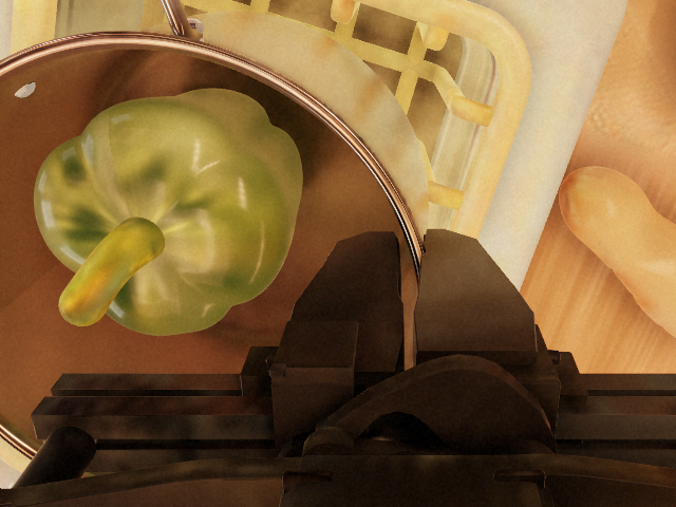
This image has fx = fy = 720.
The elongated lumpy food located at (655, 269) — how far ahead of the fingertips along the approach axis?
12.7 cm.
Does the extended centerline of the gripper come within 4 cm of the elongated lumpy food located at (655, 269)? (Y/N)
N
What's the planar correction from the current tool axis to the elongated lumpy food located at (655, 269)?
Right 9.6 cm / down 5.6 cm.
